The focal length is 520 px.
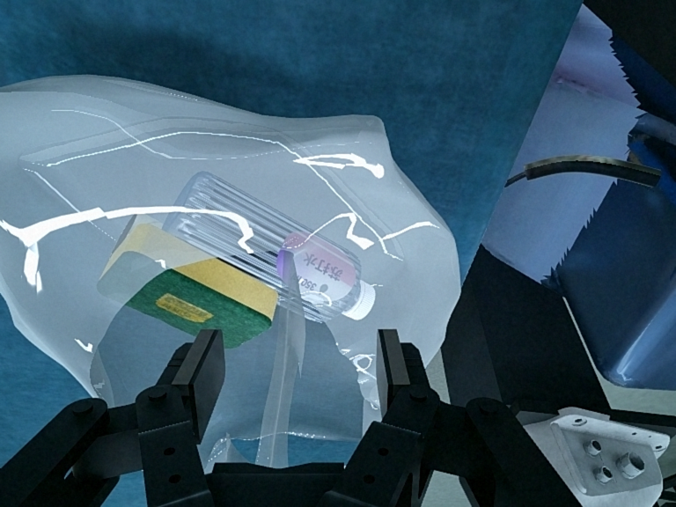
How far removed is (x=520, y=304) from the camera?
721 mm

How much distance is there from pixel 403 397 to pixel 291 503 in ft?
0.15

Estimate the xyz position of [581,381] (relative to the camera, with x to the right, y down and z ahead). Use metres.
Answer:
(0.301, 0.159, 0.638)

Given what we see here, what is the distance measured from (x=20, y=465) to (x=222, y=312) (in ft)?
0.76

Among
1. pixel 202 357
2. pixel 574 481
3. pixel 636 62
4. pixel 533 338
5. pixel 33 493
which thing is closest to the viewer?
pixel 33 493

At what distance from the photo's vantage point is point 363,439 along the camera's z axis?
4.76 inches

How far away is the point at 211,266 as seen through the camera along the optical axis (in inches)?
13.53

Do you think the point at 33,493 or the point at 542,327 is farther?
the point at 542,327

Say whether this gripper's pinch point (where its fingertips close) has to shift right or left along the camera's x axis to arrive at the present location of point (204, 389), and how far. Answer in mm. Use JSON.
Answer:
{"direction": "left", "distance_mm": 28}

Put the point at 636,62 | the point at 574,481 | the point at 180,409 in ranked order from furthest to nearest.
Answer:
the point at 636,62
the point at 574,481
the point at 180,409

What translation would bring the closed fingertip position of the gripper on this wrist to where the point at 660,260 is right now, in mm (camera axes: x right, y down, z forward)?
(291, -31, 256)

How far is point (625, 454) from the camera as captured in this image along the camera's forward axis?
569 mm

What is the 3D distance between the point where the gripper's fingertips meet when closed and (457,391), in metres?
0.59

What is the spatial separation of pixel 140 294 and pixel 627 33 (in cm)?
46.6

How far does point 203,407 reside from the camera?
6.43 inches

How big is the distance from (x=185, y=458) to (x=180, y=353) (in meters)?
0.07

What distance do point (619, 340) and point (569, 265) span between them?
122 millimetres

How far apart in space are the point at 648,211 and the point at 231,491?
472 millimetres

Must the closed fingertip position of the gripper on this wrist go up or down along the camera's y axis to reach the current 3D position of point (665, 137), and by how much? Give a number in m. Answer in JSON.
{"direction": "up", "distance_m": 0.147}

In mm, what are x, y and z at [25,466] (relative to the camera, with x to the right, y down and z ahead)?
(-73, 49, 120)

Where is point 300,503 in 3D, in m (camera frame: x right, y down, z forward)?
(-0.008, 0.054, 0.111)

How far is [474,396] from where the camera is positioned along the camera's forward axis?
0.67m

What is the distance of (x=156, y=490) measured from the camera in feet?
0.35

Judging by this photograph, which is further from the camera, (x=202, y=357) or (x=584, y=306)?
(x=584, y=306)

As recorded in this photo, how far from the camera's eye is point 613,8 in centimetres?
48.8

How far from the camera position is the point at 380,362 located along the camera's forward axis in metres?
0.17
